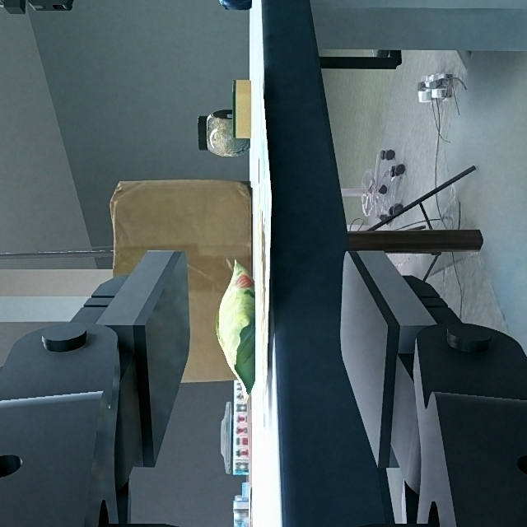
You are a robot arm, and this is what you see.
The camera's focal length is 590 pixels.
Input: In 3D, how far are the fingertips from point (282, 268) (millimeters)? Number only.
Output: 80
Input: Given the gripper's current pointing direction, how far ahead of the fingertips is point (318, 354) (millimeters)? Number only.
Output: 50
Input: How far is point (318, 354) displaced vertically from the end effector's aim, in the end effector frame (millimeters)? Number only. Positive means up.
Output: -34
Input: Estimate depth: point (290, 481). Use millimeters. Number only.
Output: 144
Input: hand lined up w/ point (290, 481) to within 40 mm?
Output: no
Input: Whether point (318, 354) is to the gripper's right.
Output: yes
